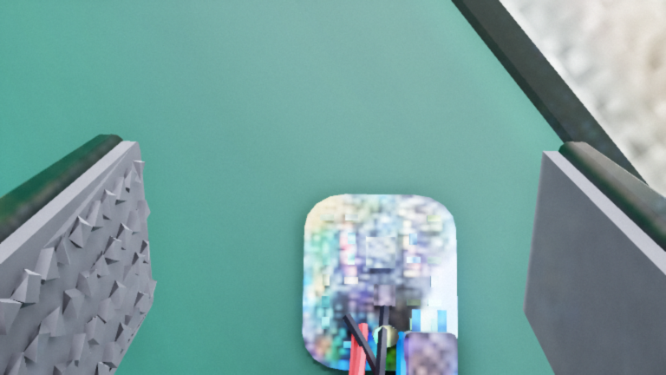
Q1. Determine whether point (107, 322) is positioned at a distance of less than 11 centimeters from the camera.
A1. yes

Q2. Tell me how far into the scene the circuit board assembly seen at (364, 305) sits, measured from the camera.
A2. 15.5 centimeters

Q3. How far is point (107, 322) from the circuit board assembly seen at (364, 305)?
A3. 8.6 centimeters

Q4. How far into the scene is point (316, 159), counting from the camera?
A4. 16.3 centimeters

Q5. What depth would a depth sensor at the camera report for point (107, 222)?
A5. 7.6 centimeters

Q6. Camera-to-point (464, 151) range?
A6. 16.3 centimeters

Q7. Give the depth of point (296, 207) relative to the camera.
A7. 16.1 centimeters

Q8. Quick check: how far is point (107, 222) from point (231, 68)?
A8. 9.7 centimeters

